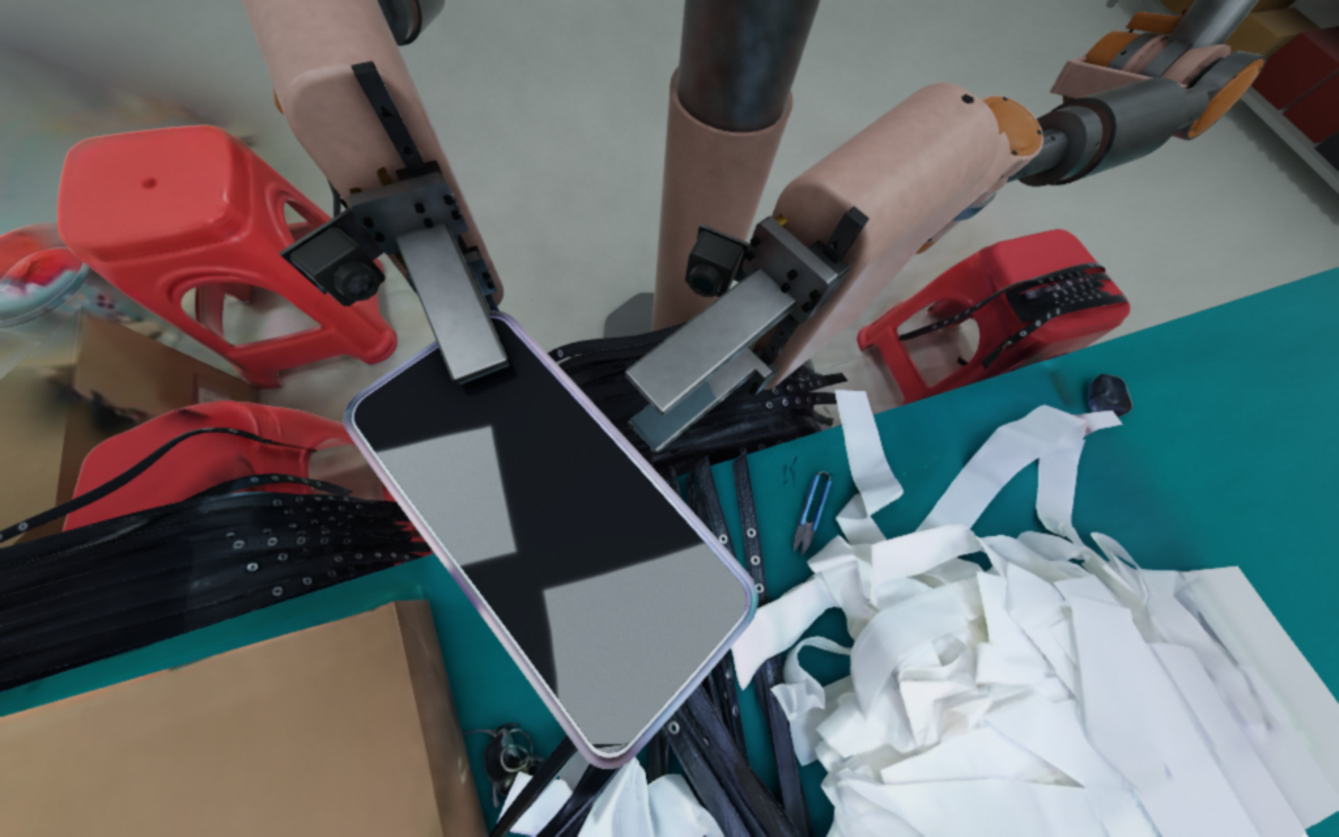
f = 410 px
| foreground pick, the white strip at <862, 430> vs the phone | The phone |
| spatial distance the white strip at <862, 430> to the black eyelet straps at <1059, 302> | 78 centimetres |
| the phone length estimate | 17 centimetres |
